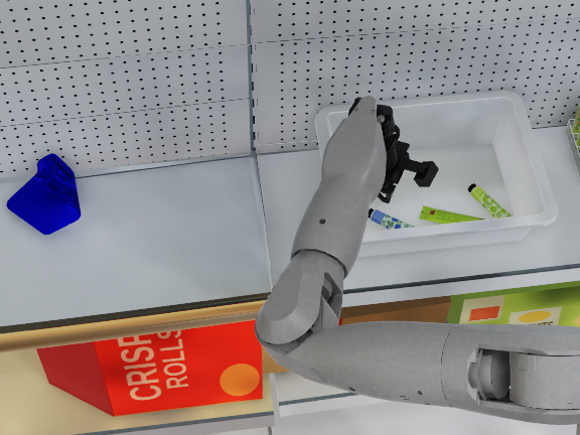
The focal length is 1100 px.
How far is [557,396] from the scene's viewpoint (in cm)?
137.3

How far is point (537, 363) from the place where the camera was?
1381 millimetres

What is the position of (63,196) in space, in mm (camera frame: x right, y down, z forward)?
(-441, -40, 2169)

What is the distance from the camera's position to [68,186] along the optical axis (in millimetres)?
2196

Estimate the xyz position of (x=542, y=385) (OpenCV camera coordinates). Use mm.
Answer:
(317, 211, 1379)

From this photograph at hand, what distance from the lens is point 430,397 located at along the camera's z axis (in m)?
1.49

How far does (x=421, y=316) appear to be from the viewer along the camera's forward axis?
237.6cm

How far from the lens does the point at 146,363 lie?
225.5cm

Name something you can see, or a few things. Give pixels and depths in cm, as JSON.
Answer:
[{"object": "small pale green tube", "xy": [491, 204], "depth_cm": 219.7}, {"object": "blue bag", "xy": [54, 207], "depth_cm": 215.6}]

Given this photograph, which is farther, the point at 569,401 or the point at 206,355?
the point at 206,355

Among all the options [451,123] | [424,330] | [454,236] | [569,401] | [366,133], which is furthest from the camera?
[451,123]

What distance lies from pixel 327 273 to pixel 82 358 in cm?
76.8

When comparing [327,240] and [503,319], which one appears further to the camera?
[503,319]

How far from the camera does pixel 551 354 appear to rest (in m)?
1.37

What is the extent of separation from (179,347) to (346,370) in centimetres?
74.1

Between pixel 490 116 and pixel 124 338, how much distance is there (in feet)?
2.84

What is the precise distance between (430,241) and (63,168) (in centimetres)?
74.2

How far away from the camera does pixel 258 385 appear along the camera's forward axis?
7.893 ft
